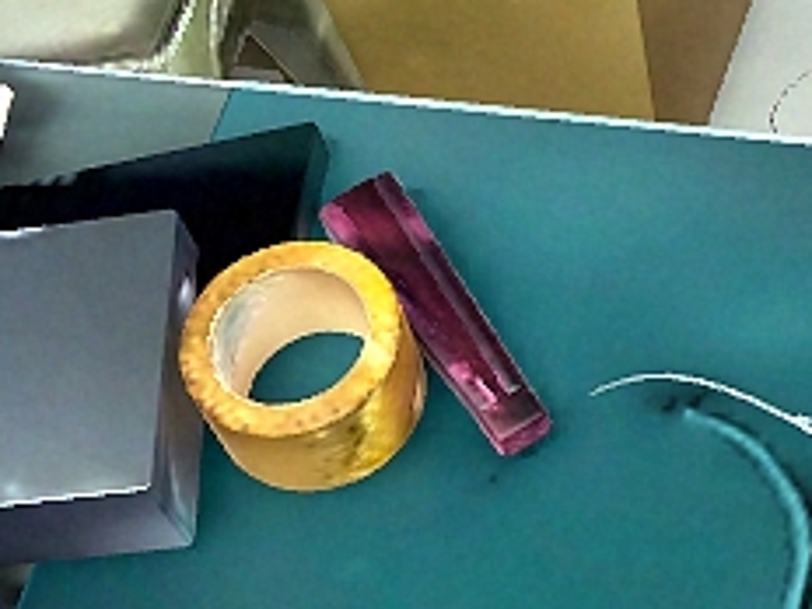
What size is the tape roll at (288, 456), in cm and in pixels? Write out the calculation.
Real size ≈ 12.4 cm
Edge pixels: (248, 256), (360, 479)
Size in pixels = √((360 - 248)² + (479 - 256)²) = 250 px
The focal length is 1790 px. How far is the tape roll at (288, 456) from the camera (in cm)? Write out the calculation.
Depth = focal length · real size / size in pixels = 1790 · 12.4 / 250 = 88.8 cm
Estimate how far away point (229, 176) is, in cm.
96.2
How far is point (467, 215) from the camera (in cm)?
96.3
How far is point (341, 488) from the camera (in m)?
0.899
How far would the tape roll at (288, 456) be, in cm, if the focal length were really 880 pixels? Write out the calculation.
Depth = focal length · real size / size in pixels = 880 · 12.4 / 250 = 43.6 cm
